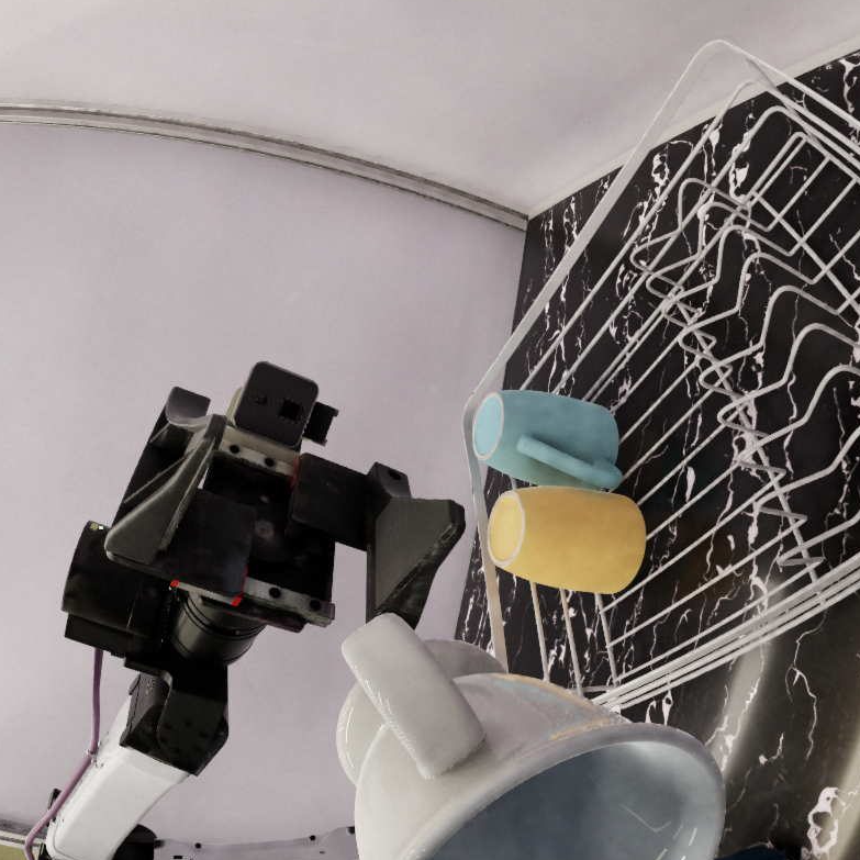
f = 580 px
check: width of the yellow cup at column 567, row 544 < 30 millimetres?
No.

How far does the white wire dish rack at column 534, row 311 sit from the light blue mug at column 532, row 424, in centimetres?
9.6

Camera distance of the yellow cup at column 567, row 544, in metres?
0.386

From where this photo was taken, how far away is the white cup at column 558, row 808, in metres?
0.155

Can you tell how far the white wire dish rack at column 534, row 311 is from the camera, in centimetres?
43.8

